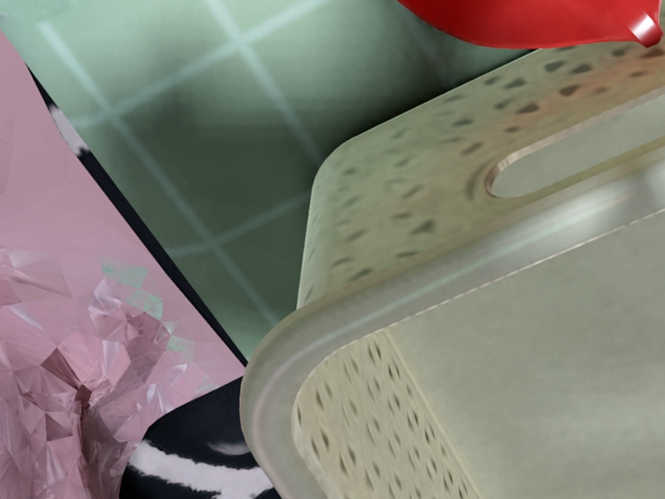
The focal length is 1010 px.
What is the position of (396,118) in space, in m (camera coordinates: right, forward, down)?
(0.017, 0.280, -0.036)

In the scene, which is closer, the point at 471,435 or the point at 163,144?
the point at 163,144

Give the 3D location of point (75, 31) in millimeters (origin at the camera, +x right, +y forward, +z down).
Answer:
(-68, 266, -58)

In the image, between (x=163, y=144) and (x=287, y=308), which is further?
(x=287, y=308)

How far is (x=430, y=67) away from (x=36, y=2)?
0.106 meters

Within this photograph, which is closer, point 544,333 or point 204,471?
point 544,333

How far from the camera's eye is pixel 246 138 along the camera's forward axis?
0.940 feet

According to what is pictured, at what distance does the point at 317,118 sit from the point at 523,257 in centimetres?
10.9

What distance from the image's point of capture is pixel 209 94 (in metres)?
0.279

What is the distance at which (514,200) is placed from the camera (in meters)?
0.213

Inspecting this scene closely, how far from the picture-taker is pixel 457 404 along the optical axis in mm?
343

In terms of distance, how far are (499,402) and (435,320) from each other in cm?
4.3

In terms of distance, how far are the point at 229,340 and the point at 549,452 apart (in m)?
0.471

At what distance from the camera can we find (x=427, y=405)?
33.9cm

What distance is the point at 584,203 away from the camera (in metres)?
0.185

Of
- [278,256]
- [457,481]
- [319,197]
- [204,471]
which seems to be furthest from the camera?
[204,471]

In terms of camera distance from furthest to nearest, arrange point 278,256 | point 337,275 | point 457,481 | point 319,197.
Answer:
point 457,481
point 278,256
point 319,197
point 337,275

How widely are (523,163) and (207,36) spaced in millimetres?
97

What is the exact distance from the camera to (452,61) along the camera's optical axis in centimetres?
27.8

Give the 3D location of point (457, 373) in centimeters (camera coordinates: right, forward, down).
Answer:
(4.1, 33.6, 4.1)

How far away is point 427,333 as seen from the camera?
326 millimetres

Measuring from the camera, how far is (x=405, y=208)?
233 mm
